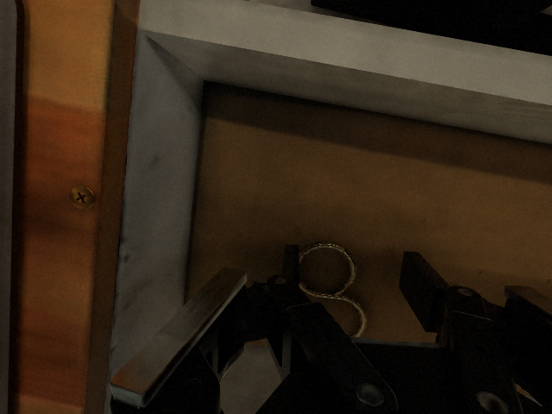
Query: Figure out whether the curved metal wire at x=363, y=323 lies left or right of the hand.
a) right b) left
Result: a)
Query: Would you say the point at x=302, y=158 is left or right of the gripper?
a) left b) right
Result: a)
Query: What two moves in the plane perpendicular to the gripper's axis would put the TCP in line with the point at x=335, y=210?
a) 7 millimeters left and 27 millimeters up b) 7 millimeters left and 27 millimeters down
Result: a)
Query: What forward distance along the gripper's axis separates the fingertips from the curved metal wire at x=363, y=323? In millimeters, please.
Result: 6 millimeters
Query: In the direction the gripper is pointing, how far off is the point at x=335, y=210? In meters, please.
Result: 0.007 meters
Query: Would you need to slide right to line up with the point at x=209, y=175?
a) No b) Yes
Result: a)
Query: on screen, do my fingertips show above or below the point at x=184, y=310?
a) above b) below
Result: a)
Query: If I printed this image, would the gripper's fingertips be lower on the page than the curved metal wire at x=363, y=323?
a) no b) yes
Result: a)
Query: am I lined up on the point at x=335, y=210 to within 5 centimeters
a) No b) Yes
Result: b)
